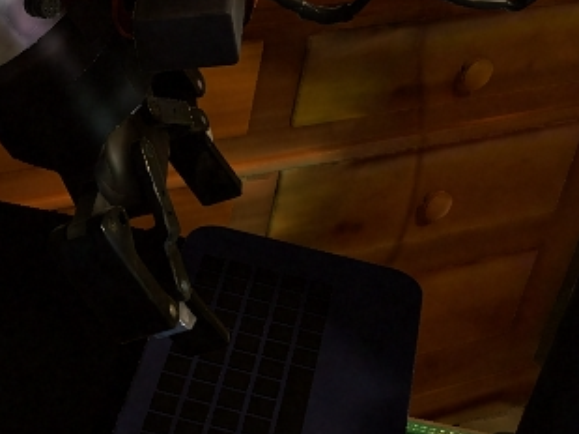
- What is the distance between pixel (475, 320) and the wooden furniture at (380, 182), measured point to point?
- 0.40 meters
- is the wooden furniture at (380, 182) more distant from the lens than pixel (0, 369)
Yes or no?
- Yes
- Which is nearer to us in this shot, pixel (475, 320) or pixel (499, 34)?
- Pixel (499, 34)
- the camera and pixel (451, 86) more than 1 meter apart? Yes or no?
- Yes
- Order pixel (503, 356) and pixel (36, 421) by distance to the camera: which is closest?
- Pixel (36, 421)
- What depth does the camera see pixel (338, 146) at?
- 1.80 meters
